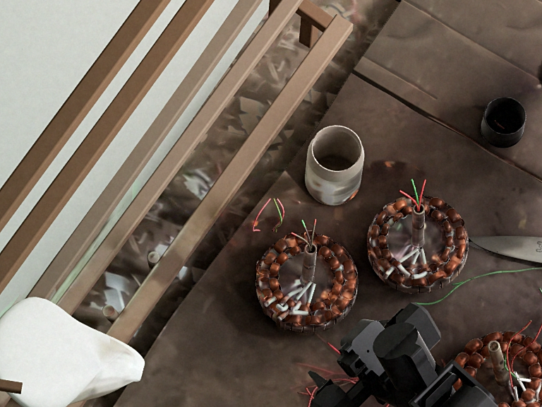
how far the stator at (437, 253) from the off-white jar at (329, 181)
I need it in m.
0.17m
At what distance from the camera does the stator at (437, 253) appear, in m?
3.91m
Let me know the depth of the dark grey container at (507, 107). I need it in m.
4.02m
